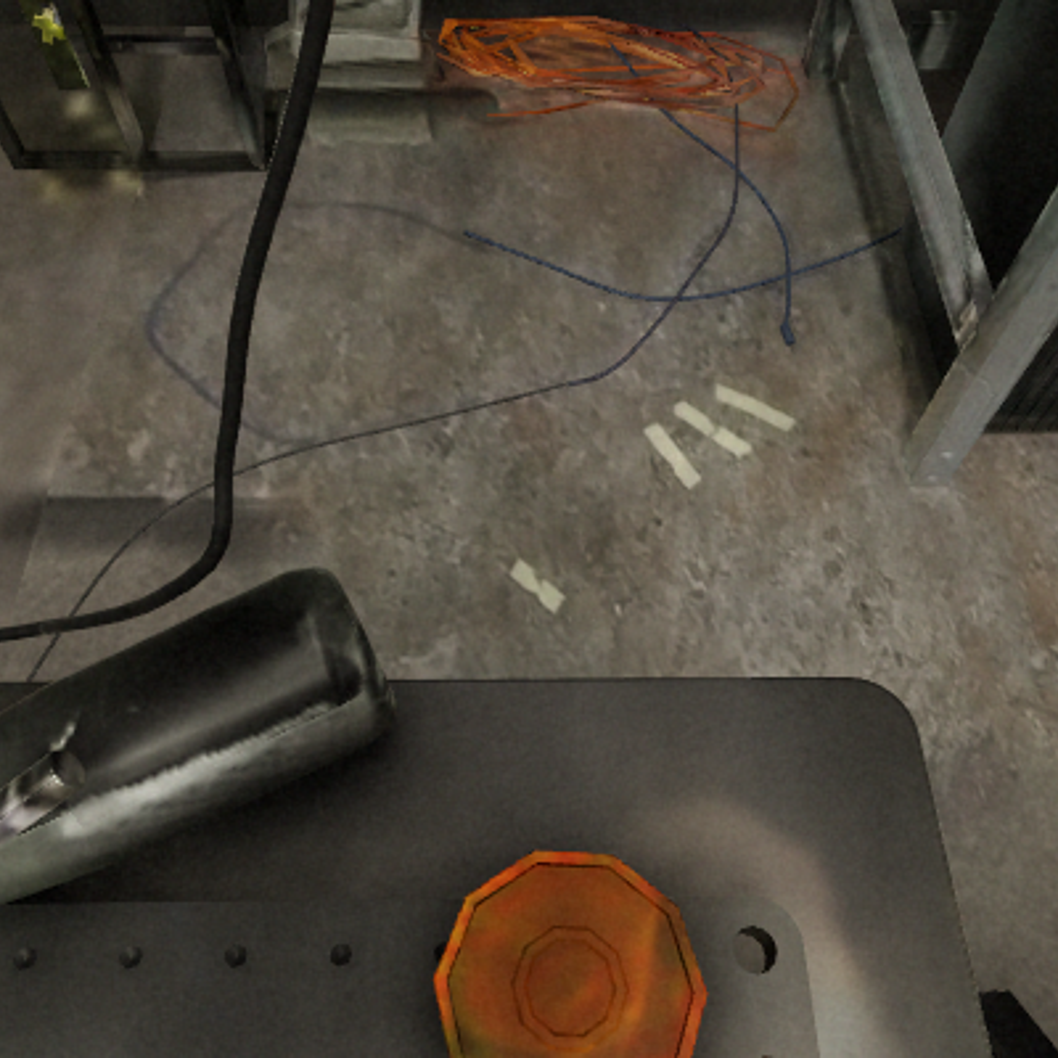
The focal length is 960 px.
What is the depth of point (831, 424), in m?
1.269
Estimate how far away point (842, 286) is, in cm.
139.9
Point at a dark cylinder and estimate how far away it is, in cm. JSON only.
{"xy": [263, 662], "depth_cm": 23.4}
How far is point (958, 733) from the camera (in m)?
1.053
